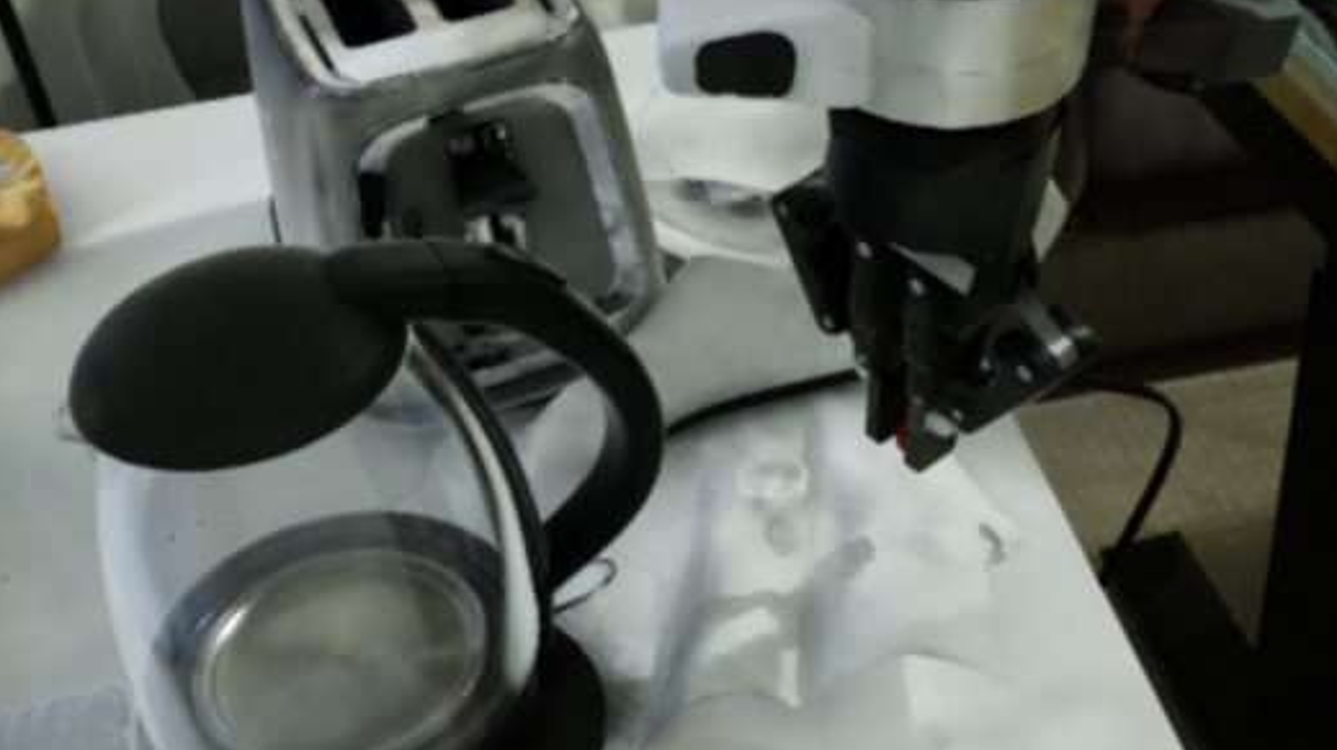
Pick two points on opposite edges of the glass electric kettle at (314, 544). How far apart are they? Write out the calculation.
Actual size ≈ 21.1 cm
Edges: (109, 608), (664, 437)
Size in the image = √((664 − 109)² + (608 − 437)²) = 581 px
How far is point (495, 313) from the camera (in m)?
0.562
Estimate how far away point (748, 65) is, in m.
0.484
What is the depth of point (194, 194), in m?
1.017
